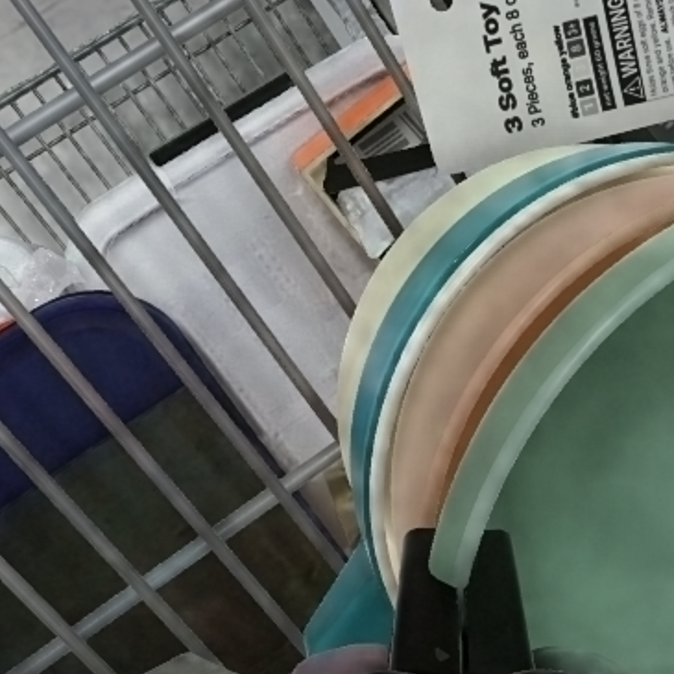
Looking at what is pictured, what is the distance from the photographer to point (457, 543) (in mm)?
111

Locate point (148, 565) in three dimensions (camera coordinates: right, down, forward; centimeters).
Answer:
(-12.3, 15.2, 62.3)

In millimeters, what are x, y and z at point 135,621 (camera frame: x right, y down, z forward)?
(-133, 191, 635)

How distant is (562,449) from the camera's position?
0.152 m

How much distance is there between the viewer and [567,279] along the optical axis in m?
0.132

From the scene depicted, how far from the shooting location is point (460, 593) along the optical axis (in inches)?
4.40

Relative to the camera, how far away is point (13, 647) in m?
0.624

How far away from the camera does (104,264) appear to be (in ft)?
0.664

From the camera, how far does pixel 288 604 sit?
0.653 meters

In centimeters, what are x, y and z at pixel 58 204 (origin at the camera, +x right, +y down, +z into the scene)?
(-5.9, -2.9, 19.7)

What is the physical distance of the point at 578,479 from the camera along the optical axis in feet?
0.508

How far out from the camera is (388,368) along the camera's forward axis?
0.159m
